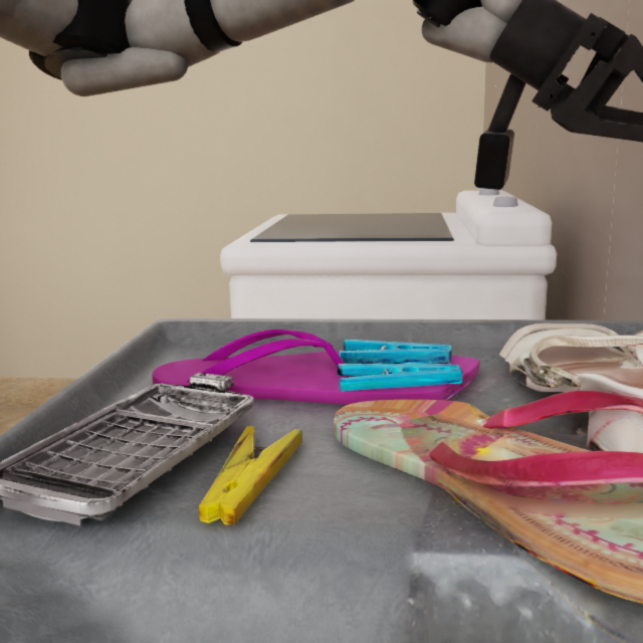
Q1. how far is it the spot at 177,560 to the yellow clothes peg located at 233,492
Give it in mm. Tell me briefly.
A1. Estimated: 41mm.

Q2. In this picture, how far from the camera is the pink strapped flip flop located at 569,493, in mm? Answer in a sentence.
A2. It's 334mm away.

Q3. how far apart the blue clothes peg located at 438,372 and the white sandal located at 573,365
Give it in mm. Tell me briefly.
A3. Around 100mm.

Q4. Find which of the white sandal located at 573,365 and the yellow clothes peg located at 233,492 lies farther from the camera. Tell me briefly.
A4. The white sandal.

